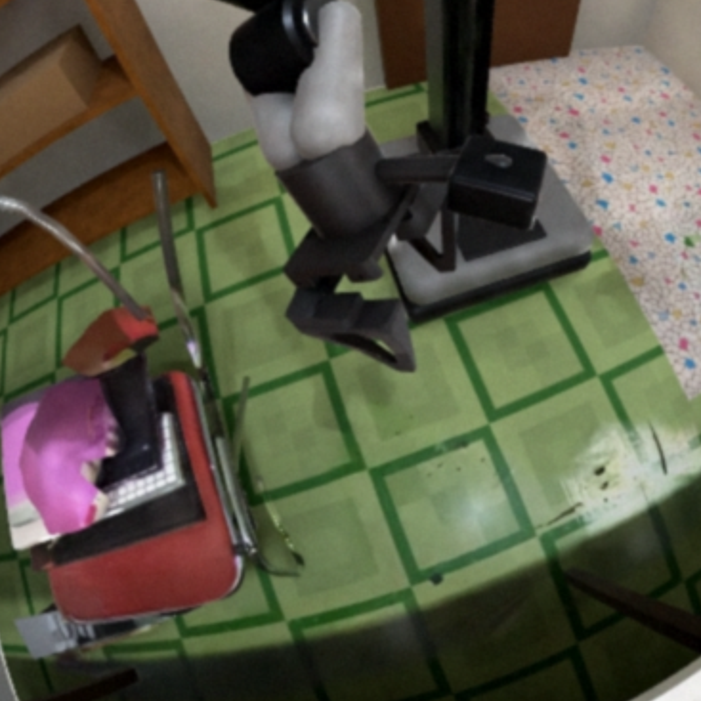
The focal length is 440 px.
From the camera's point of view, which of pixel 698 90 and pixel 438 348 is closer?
pixel 438 348

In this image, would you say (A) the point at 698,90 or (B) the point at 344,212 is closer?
(B) the point at 344,212

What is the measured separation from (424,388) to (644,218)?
2.778ft

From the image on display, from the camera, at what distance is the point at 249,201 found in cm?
131.0

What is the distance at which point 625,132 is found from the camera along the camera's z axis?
1178 millimetres

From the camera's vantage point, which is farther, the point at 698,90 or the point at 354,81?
the point at 698,90

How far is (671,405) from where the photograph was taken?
2.866 feet

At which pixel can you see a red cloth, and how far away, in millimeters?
(115, 323), 618 millimeters

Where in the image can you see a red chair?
(130, 575)

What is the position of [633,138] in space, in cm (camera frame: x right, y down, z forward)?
(96.6, -73.1, 116.4)

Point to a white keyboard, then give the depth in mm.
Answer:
[172, 442], 573 mm

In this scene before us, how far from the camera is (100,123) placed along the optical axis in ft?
3.92

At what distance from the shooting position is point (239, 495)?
0.61 meters

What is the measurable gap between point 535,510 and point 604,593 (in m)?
0.31

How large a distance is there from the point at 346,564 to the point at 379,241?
0.88 meters

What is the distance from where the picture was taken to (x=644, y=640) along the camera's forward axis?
697 mm

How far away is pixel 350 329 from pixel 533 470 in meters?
0.83

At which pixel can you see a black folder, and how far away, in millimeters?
(157, 522), 559 millimeters

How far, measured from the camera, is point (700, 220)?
1.02m

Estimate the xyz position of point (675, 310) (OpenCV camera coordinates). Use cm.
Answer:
(87.0, -9.8, 94.9)

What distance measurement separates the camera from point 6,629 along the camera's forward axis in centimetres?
95.3
